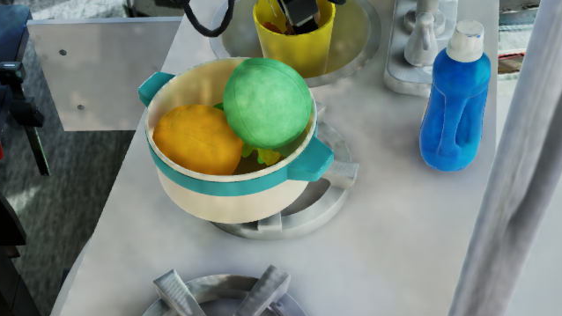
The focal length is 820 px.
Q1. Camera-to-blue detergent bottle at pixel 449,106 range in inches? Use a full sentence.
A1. The range from the camera to the blue detergent bottle at pixel 449,106 is 23.3in.

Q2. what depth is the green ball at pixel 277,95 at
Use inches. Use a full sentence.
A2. The image puts the green ball at pixel 277,95 at a depth of 22.0in.

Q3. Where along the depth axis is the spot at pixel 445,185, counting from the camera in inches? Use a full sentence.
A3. The estimated depth of the spot at pixel 445,185 from the camera is 25.5in.

